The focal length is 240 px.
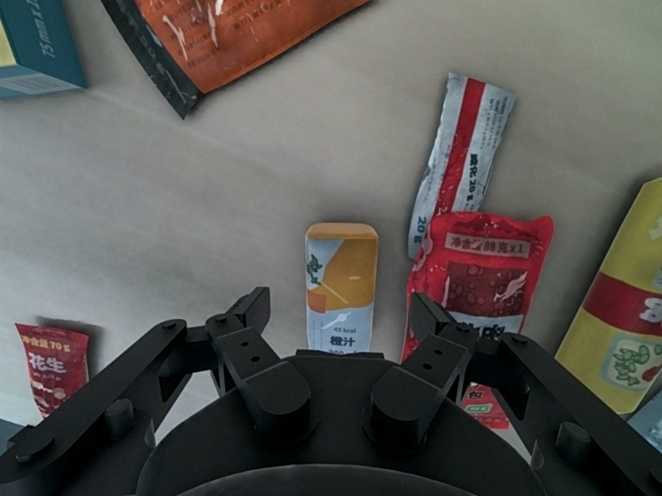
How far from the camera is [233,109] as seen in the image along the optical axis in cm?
20.1

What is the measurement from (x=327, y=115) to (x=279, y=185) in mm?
71

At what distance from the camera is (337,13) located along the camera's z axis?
17.2 centimetres

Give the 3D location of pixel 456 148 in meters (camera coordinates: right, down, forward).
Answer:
(0.099, -0.078, 0.189)

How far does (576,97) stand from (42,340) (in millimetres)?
554

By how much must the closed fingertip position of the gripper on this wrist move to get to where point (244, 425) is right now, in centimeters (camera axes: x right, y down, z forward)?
(-2.6, 0.9, -9.5)

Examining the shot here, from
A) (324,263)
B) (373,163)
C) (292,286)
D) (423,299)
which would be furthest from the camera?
(292,286)

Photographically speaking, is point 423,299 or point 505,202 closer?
point 423,299

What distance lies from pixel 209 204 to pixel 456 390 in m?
0.230

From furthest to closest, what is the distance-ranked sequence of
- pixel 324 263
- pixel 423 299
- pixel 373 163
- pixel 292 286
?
pixel 292 286, pixel 373 163, pixel 324 263, pixel 423 299

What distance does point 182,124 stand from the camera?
206 mm

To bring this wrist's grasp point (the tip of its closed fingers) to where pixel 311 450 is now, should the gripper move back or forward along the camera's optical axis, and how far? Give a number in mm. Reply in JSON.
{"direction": "back", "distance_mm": 100}

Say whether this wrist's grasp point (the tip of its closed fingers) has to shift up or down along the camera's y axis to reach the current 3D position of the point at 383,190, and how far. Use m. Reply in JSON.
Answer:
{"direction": "up", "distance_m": 0.084}

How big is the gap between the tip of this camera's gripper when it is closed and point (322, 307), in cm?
4.0

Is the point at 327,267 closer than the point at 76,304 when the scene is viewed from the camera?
Yes

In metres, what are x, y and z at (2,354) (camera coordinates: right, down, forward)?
(-0.390, 0.126, 0.283)

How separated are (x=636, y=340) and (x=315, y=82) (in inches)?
12.94

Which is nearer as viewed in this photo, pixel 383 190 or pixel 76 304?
pixel 383 190

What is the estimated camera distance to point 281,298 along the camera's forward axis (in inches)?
9.79

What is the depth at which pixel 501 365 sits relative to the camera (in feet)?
0.294

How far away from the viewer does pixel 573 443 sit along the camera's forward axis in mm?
55

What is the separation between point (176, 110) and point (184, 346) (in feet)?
0.638

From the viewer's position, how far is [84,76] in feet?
0.651

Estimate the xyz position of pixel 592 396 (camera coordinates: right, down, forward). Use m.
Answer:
(0.072, 0.041, 0.065)

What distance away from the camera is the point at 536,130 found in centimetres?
19.7

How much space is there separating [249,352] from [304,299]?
0.177 m

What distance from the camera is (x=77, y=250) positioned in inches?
9.54
